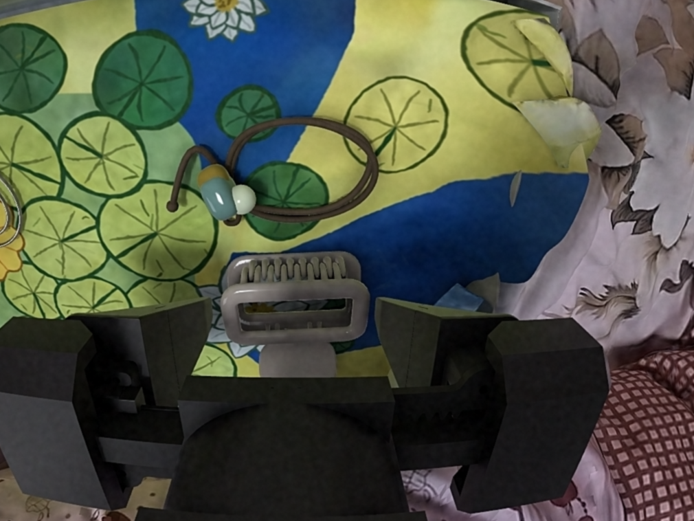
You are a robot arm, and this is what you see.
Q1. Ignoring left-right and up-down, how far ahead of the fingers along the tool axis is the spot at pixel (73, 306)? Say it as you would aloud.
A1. Eighteen millimetres

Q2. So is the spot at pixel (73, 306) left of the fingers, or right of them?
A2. Left

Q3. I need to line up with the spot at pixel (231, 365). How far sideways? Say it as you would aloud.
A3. Thirty-seven millimetres left

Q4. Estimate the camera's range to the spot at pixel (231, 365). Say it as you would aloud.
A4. Two hundred fifty-eight millimetres

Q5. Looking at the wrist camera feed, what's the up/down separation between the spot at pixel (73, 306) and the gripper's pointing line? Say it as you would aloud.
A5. Twelve millimetres down

